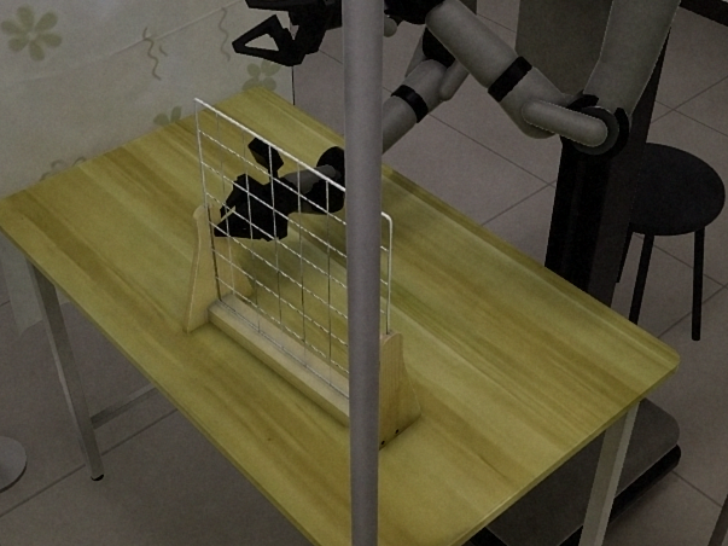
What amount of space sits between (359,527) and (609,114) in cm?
69.6

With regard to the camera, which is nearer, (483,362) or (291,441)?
(291,441)

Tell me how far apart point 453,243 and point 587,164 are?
0.282 meters

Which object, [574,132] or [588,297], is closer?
[574,132]

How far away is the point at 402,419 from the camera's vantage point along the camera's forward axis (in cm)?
140.2

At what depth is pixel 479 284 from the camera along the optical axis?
1645mm

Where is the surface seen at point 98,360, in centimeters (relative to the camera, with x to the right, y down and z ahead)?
(-65.0, 21.4, 254.5)

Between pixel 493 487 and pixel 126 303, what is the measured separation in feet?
2.098

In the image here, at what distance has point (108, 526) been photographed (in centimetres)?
218.3

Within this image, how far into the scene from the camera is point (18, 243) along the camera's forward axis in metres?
1.723

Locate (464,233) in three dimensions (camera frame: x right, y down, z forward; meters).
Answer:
(0.166, -0.065, 1.739)

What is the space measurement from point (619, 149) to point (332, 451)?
543mm

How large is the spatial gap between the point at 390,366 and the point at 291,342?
246 mm

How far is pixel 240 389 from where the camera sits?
147.9cm

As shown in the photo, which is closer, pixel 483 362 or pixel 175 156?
pixel 483 362

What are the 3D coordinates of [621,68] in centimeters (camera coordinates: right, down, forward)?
(31.6, -25.1, 129.4)

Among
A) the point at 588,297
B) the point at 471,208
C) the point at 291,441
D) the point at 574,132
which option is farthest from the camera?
the point at 471,208

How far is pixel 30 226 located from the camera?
175.7 centimetres

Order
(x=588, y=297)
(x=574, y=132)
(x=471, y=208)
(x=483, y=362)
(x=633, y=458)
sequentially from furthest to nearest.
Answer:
(x=471, y=208) > (x=633, y=458) > (x=588, y=297) > (x=483, y=362) > (x=574, y=132)

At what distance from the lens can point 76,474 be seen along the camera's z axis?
2285 mm

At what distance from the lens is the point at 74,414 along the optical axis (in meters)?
2.122

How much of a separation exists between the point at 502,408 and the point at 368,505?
2.149 feet

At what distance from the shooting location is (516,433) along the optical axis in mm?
1418
